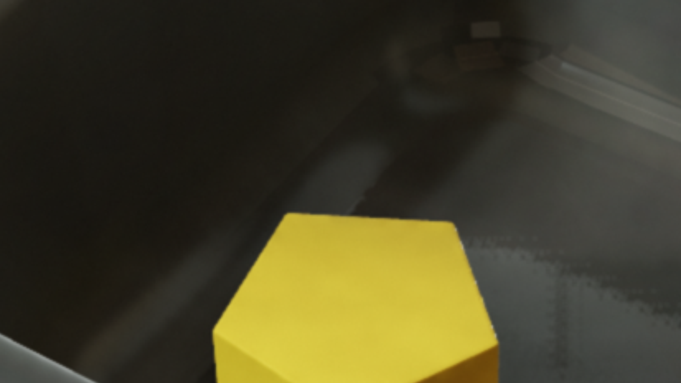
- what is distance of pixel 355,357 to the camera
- Close to 15.4 in.
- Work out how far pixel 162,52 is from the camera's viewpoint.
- Estimated at 17.3 in.
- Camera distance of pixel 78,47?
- Pixel 78,47 sits about 16.7 in away.
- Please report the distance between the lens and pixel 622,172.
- About 18.6 in.
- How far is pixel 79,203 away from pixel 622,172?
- Around 3.8 in, point to point.
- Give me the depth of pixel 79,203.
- Roughly 17.0 in from the viewpoint.
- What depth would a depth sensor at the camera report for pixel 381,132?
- Around 18.9 in.
